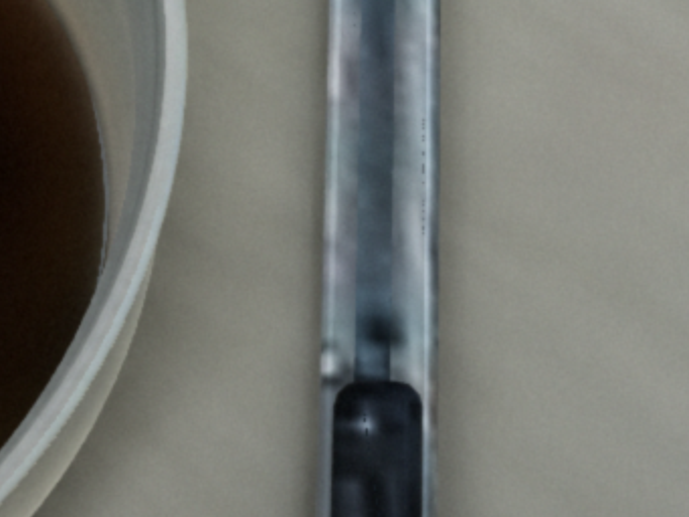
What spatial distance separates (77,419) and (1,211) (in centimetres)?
3.7

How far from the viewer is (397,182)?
23.0cm

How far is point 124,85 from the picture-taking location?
207mm

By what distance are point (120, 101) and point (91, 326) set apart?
0.046 m

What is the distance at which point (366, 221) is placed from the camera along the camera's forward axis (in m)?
0.228

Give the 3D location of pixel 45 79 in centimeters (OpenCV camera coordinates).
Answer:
(-3.1, -1.9, 21.6)

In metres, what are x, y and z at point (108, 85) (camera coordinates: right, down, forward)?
(-0.024, -0.018, 0.211)

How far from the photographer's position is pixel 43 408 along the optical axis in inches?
6.48

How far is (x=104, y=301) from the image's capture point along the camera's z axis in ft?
0.552

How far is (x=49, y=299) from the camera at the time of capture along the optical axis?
0.680 ft

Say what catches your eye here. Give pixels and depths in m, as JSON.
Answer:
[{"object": "silver utility knife", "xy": [382, 513], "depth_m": 0.212}]

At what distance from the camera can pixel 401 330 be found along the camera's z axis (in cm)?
22.3

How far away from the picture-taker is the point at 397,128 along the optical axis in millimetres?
232
